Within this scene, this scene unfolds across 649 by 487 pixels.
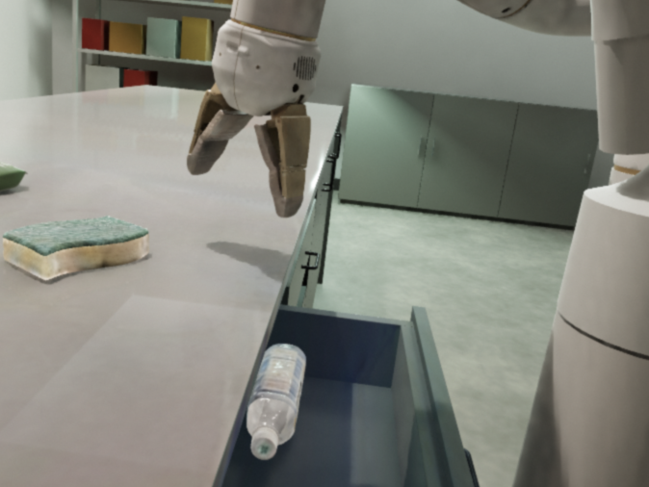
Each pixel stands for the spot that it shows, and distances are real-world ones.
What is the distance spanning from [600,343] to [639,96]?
0.189 meters

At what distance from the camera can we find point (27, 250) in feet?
1.573

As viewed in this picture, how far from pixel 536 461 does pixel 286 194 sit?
322 millimetres

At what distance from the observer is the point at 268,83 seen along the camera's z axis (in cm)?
49.0

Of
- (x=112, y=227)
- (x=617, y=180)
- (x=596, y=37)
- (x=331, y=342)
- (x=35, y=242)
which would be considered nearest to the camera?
(x=596, y=37)

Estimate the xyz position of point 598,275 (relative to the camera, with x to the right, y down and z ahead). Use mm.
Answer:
(212, 24, 471)

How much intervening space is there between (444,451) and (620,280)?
0.234 metres

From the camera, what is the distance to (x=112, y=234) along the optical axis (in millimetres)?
533

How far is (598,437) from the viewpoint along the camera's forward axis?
48.5 centimetres

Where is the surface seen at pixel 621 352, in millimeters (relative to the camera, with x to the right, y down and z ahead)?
(224, 82, 464)

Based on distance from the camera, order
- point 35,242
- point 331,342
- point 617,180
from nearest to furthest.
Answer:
point 35,242, point 617,180, point 331,342

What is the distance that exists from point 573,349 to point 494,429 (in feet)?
4.986

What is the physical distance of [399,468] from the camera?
2.350 feet

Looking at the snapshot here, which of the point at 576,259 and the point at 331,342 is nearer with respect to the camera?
the point at 576,259

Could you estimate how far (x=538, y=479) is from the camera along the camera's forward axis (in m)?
0.537

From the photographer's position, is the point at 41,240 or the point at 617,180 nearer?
the point at 41,240

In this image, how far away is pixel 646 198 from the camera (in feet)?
1.490

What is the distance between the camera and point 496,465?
1732mm

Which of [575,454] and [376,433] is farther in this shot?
[376,433]

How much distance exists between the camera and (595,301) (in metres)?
0.474

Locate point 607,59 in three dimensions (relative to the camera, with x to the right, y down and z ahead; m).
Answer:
(0.205, -0.135, 0.433)

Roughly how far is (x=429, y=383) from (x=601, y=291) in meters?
0.268

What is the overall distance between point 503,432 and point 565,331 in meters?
1.514
